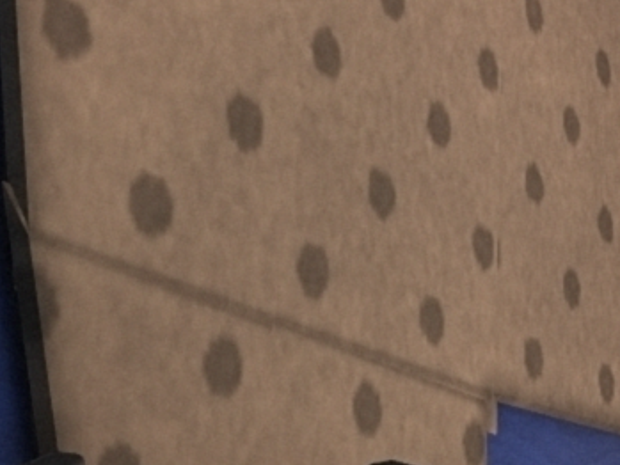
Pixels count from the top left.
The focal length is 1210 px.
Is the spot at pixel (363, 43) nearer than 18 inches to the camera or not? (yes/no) yes
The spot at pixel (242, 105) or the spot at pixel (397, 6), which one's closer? the spot at pixel (242, 105)
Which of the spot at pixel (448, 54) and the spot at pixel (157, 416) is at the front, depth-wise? the spot at pixel (157, 416)
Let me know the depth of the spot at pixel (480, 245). 9.1 inches
